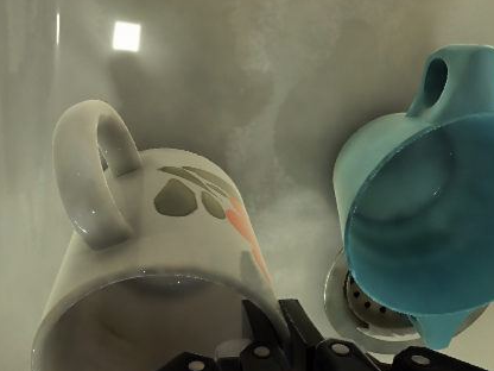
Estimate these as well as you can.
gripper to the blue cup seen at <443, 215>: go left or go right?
Looks like right.

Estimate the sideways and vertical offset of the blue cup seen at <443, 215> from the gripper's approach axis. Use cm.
Move 11.3 cm right and 2.7 cm up.

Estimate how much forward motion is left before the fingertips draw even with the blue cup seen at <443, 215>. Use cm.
8.2 cm more.

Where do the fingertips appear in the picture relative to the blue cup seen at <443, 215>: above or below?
In the picture, the fingertips are below the blue cup seen at <443, 215>.

